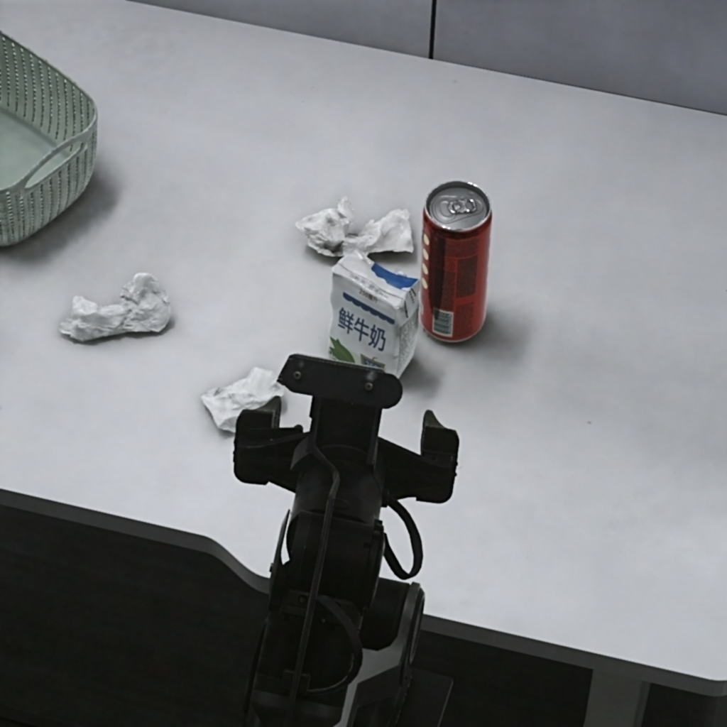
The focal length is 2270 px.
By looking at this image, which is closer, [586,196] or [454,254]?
[454,254]

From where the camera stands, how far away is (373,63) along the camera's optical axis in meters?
2.148

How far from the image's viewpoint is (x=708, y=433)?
1882 mm

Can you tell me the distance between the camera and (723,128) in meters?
2.097

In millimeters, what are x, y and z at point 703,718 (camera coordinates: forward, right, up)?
(2559, 384, -401)

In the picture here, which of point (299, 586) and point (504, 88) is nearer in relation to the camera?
point (299, 586)

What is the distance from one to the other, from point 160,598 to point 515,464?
2.932 feet

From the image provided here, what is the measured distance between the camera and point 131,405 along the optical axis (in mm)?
1898

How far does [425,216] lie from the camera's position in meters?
1.840

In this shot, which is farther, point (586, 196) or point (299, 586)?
point (586, 196)

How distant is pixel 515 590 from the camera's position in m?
1.787

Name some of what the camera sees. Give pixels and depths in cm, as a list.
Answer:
- green basket (31, 170): 192.6 cm
- red drink can (456, 293): 188.2 cm
- white crumpled tissue (373, 237): 198.0 cm

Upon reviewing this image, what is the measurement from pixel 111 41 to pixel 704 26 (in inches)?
22.14

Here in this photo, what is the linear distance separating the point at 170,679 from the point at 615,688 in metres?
0.564

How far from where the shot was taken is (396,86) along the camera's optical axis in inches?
83.83

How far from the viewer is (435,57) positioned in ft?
7.058

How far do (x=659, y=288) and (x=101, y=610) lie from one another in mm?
942

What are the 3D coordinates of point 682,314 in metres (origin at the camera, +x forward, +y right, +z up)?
(1.960, 0.276, 0.042)
